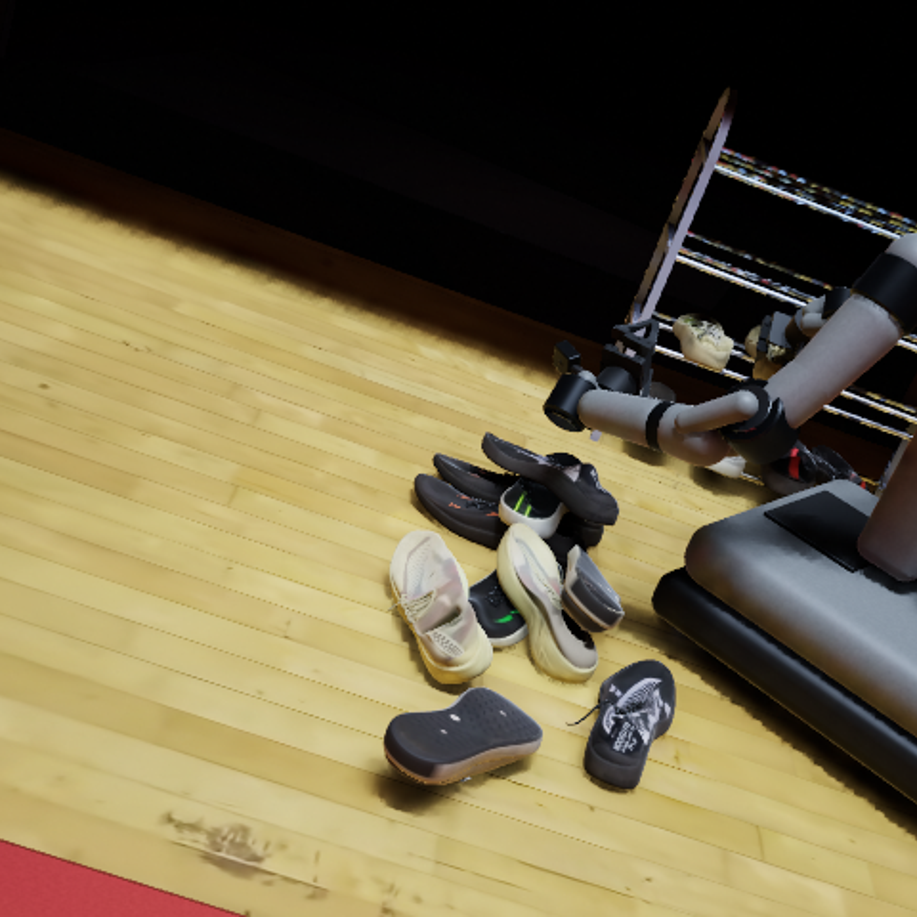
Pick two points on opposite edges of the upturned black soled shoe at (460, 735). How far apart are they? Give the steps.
Real size ~ 7.9 cm
Endpoints: (450, 705), (475, 775)
Size in pixels = sqrt((475 - 450)**2 + (775 - 705)**2) = 74 px
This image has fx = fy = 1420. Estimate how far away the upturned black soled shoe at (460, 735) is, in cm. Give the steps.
Distance = focal length * real size / size in pixels = 1420 * 7.9 / 74 = 151.6 cm
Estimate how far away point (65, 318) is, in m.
2.172
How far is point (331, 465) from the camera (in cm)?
205.7
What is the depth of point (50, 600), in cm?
154.5
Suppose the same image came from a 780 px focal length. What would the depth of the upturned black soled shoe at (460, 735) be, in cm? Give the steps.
Distance = focal length * real size / size in pixels = 780 * 7.9 / 74 = 83.3 cm
